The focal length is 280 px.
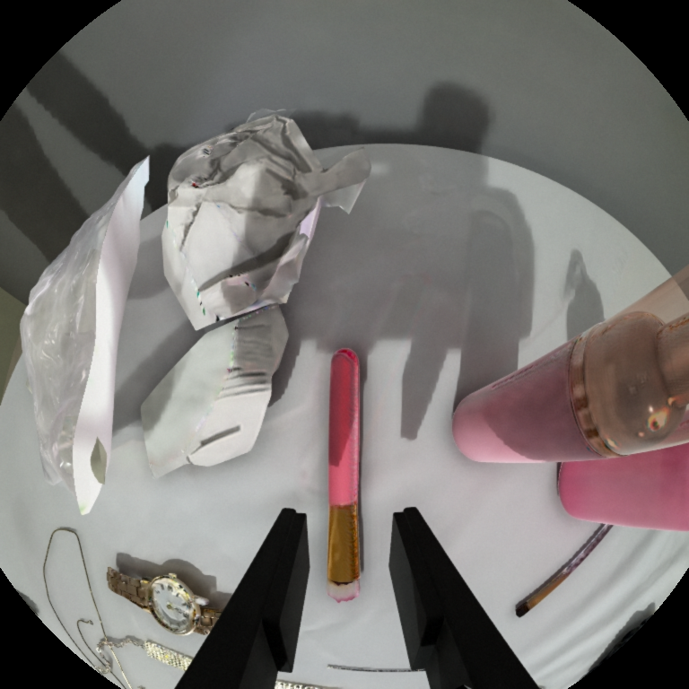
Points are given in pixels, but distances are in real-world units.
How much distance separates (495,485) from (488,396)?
58mm

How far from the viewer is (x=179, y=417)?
105 millimetres

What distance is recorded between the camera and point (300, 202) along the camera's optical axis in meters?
0.098

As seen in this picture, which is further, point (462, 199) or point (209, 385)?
point (462, 199)

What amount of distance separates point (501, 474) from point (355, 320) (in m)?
0.109

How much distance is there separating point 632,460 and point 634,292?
0.205m

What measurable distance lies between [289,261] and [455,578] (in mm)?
89

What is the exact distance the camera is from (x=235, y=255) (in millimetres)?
106

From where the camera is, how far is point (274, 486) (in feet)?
0.374

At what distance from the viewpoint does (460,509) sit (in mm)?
110

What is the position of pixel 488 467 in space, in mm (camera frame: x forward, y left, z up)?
(117, -71, -60)

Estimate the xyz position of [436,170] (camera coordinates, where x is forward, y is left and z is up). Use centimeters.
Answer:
(19.3, -7.5, 14.2)

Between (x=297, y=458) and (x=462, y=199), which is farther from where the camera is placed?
(x=462, y=199)

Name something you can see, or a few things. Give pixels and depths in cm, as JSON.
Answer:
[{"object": "crumpled white tissues", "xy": [221, 221], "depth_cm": 10.0}, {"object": "thin brush", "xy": [537, 597], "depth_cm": 8.4}, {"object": "pink makeup brush", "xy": [346, 523], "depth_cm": 9.9}, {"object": "light pink pump bottle", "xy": [502, 424], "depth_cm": 7.9}, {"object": "gold wristwatch", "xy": [171, 614], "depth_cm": 7.4}, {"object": "translucent plastic bag", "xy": [72, 287], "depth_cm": 7.4}]

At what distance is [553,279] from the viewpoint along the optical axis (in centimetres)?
15.9

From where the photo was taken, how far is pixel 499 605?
0.289 feet

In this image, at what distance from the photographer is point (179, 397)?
109mm
